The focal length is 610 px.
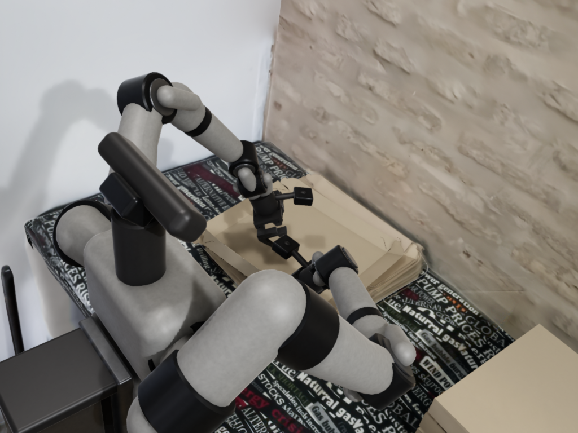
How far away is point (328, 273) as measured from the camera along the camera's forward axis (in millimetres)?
1073

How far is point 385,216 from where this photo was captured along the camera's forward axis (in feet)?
5.44

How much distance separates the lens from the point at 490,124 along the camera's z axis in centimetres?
130.1

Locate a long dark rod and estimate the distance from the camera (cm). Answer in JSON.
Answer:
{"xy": [8, 299], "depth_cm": 146.9}

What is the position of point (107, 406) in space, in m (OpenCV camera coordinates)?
(-0.233, 0.244, 0.782)

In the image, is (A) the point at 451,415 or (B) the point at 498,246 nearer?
(A) the point at 451,415

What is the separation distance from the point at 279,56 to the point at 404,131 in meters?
0.51

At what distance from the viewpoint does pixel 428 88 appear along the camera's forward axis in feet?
4.60

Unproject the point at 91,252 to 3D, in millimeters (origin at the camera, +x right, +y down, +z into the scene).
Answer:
(-247, 45, 761)

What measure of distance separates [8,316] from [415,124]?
1.10m

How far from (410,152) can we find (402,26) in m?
0.30

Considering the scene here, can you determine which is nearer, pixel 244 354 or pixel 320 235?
pixel 244 354

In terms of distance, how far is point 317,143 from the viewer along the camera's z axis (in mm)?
1791

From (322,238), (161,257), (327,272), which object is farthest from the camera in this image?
(322,238)

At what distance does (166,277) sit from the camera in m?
0.73

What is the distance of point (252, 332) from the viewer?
0.62m

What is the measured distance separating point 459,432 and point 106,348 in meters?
0.65

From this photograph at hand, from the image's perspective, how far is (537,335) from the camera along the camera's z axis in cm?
126.1
